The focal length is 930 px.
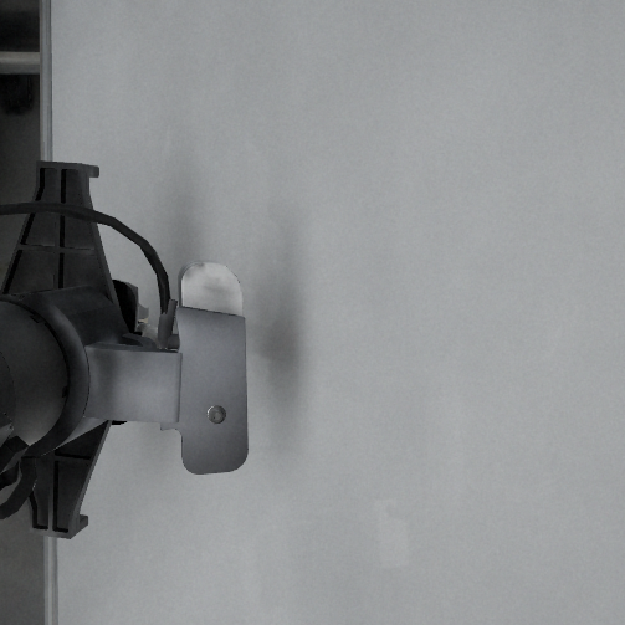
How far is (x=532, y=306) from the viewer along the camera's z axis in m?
0.369

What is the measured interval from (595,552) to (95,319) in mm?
206

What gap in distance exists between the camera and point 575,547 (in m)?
0.340

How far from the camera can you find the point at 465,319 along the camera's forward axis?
394 mm

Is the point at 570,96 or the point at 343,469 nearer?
the point at 570,96

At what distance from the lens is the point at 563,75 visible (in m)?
0.373

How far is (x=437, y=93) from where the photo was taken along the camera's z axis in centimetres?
42.2

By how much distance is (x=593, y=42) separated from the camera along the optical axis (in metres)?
0.364

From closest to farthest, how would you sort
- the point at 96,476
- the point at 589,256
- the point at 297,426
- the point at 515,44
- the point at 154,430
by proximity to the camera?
the point at 589,256 → the point at 515,44 → the point at 297,426 → the point at 154,430 → the point at 96,476

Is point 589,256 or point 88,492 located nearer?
point 589,256

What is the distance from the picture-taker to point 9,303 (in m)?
0.338

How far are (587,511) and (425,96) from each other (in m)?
0.198

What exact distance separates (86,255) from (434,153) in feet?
0.519

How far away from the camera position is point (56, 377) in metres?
0.329

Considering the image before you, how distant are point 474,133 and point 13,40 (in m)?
1.234

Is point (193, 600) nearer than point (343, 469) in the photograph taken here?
No

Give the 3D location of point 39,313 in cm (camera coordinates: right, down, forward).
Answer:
(-10.0, 0.1, 34.1)

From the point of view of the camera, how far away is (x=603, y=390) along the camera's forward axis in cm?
34.1

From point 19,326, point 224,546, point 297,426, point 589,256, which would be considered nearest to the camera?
point 19,326

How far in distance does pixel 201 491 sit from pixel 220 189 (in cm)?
17.4

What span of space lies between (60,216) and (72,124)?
13.28 inches

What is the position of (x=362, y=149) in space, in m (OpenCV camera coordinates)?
(0.024, -0.078, 0.455)

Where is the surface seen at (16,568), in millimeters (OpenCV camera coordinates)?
(-407, 352, 1256)
